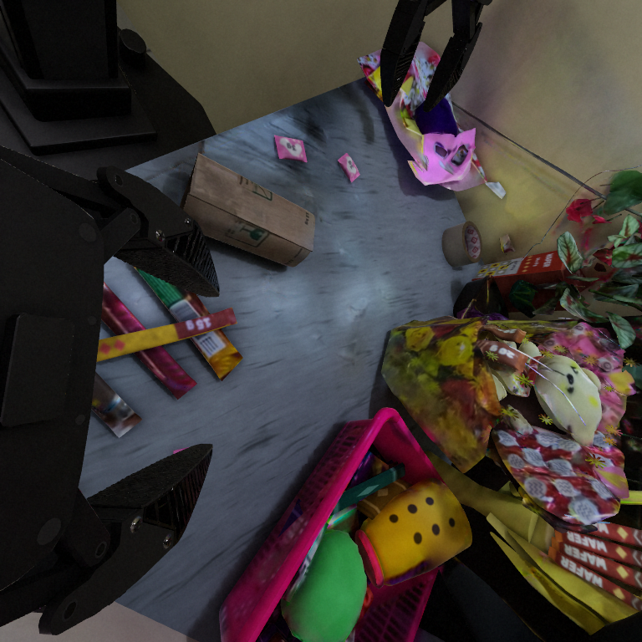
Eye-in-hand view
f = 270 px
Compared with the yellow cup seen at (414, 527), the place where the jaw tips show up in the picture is higher.
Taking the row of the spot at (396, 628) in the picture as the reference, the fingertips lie above it.
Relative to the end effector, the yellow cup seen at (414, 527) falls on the right.
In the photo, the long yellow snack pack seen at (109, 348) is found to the left of the gripper.
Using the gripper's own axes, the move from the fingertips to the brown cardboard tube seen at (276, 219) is 1.2 centimeters to the right, 16.1 centimeters up and 8.5 centimeters forward.
